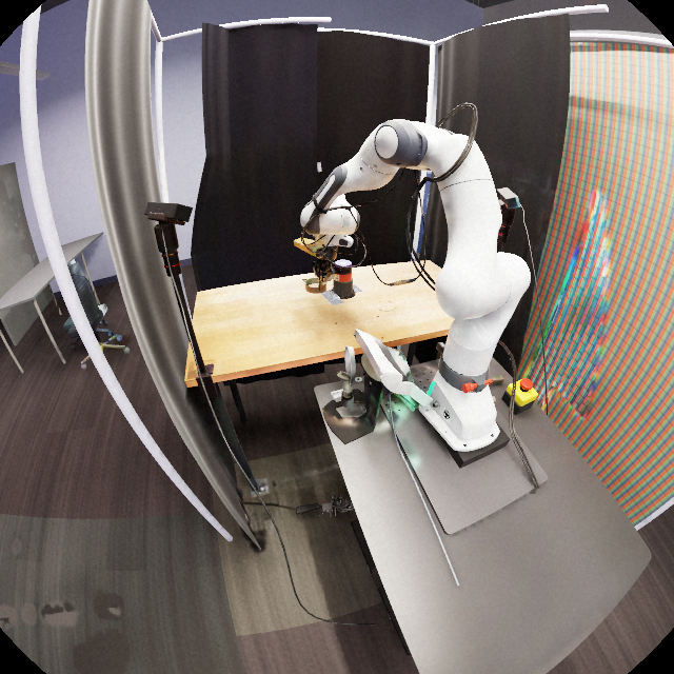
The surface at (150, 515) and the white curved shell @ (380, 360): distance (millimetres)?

1494

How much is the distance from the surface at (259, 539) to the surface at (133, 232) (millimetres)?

1334

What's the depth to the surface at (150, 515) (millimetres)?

1193

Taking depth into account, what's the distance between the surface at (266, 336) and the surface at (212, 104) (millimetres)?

1040

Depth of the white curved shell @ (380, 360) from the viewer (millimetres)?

602

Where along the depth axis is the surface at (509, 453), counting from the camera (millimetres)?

635

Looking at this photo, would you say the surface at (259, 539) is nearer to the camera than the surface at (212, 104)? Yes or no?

No

